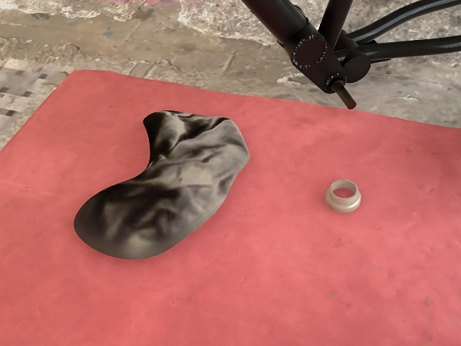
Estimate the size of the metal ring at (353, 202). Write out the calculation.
Actual size ≈ 3.8 cm
Opposite edges: (325, 196), (361, 196)
Size in pixels = 361 - 325 = 36 px
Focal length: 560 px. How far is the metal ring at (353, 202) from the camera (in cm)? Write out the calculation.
Distance from the camera = focal length · actual size / size in pixels = 560 · 3.8 / 36 = 59.1 cm
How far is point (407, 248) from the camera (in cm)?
58.4
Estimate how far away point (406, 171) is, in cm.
64.7
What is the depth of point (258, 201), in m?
0.66
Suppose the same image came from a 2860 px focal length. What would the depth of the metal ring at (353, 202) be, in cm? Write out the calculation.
Distance from the camera = focal length · actual size / size in pixels = 2860 · 3.8 / 36 = 301.9 cm
